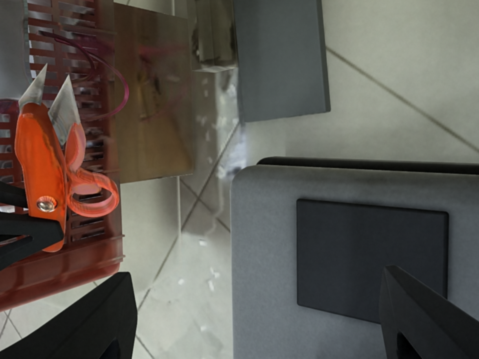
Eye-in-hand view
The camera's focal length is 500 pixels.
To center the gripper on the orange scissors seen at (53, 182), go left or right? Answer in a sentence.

With respect to the fingers, the orange scissors seen at (53, 182) is located on the left.

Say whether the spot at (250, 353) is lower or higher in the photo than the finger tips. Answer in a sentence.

The spot at (250, 353) is lower in the photo.

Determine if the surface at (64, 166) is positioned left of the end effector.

yep

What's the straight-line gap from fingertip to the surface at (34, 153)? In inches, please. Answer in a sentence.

Distance from the claw tips to the surface at (34, 153) is estimated at 6.9 inches.

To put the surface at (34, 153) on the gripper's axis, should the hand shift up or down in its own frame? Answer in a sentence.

In the tool frame, pointing straight at the surface at (34, 153) requires the gripper to move down.

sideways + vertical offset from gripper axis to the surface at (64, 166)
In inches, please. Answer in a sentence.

The alignment correction needed for the surface at (64, 166) in the gripper's own frame is 4.0 inches left and 1.7 inches down.

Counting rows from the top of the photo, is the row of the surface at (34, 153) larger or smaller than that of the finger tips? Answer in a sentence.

The row number is smaller for the surface at (34, 153).

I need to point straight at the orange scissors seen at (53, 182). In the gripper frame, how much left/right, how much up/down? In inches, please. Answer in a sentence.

The alignment correction needed for the orange scissors seen at (53, 182) in the gripper's frame is 4.2 inches left and 1.9 inches down.

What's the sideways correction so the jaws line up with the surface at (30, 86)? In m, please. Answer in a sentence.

The TCP must translate sideways to align with the surface at (30, 86), by 0.104 metres left.

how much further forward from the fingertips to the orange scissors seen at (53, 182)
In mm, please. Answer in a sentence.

Along the tool axis, the orange scissors seen at (53, 182) sits beyond the tool tip by 140 millimetres.

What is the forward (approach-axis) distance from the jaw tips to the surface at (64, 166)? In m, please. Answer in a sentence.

Along where the gripper points, the separation between its tips and the surface at (64, 166) is 0.146 metres.

